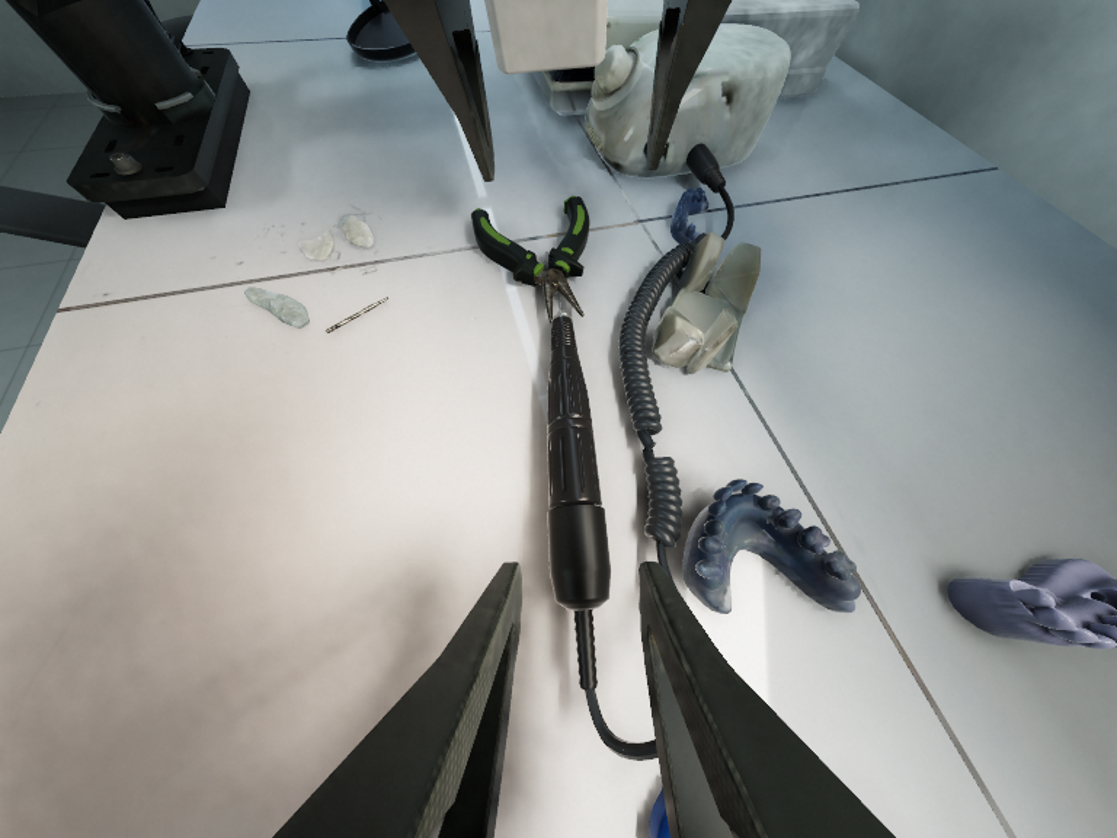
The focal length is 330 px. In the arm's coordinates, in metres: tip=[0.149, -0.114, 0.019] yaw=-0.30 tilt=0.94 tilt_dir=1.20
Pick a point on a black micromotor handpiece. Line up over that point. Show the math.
Black micromotor handpiece: pixel (579, 566)
Where the gripper would land: (572, 574)
Gap right in the image ≈ 0.002 m
Gap up in the image ≈ 0.003 m
Image right, in the arm's axes = (cos(yaw), sin(yaw)) = (cos(-0.30), sin(-0.30)) = (0.955, -0.296)
Image up, in the arm's axes = (-sin(yaw), cos(yaw)) = (0.296, 0.955)
Move = gap right × image right + gap up × image up = 0.002 × (0.955, -0.296) + 0.003 × (0.296, 0.955) = (0.003, 0.002) m
Goal = tip + move = (0.149, -0.114) + (0.003, 0.002) = (0.152, -0.112) m
Distance to move = √(0.003² + 0.002²) = 0.004 m
Lined up before moving (within 0.02 m)? 0.004 < 0.02, so yes
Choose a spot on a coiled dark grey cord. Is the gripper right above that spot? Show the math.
Coiled dark grey cord: pixel (633, 328)
Where the gripper would land: (572, 574)
Gap right in the image ≈ 0.036 m
Gap up in the image ≈ 0.128 m
Image right, in the arm's axes = (cos(yaw), sin(yaw)) = (cos(-0.30), sin(-0.30)) = (0.955, -0.296)
Image up, in the arm's axes = (-sin(yaw), cos(yaw)) = (0.296, 0.955)
Move = gap right × image right + gap up × image up = 0.036 × (0.955, -0.296) + 0.128 × (0.296, 0.955) = (0.072, 0.112) m
Goal = tip + move = (0.149, -0.114) + (0.072, 0.112) = (0.221, -0.002) m
Distance to move = √(0.072² + 0.112²) = 0.133 m
Lined up (within 0.02 m)? 0.133 ≥ 0.02, so no
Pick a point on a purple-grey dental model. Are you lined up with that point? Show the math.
Purple-grey dental model: pixel (1071, 588)
Where the gripper would land: (572, 574)
Gap right in the image ≈ 0.213 m
Gap up in the image ≈ -0.001 m
Image right, in the arm's axes = (cos(yaw), sin(yaw)) = (cos(-0.30), sin(-0.30)) = (0.955, -0.296)
Image up, in the arm's axes = (-sin(yaw), cos(yaw)) = (0.296, 0.955)
Move = gap right × image right + gap up × image up = 0.213 × (0.955, -0.296) + (-0.001) × (0.296, 0.955) = (0.203, -0.064) m
Goal = tip + move = (0.149, -0.114) + (0.203, -0.064) = (0.352, -0.178) m
Distance to move = √(0.203² + (-0.064)²) = 0.213 m
Lined up (within 0.02 m)? 0.213 ≥ 0.02, so no
